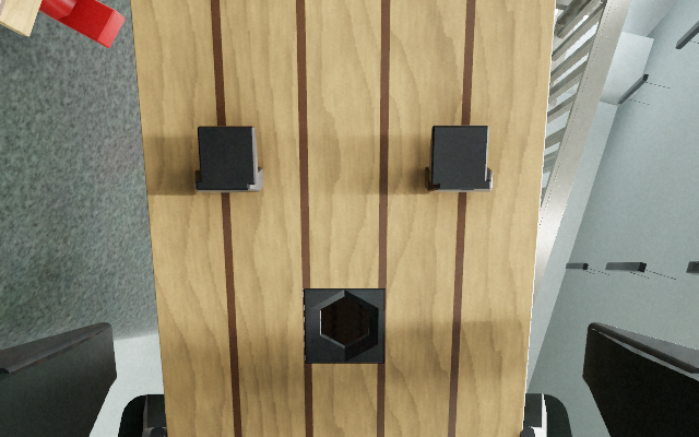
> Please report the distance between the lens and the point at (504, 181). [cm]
about 10.6 cm
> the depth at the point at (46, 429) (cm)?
about 8.3 cm
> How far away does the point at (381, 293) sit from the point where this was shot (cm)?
about 11.1 cm
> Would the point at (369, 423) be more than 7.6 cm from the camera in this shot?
yep
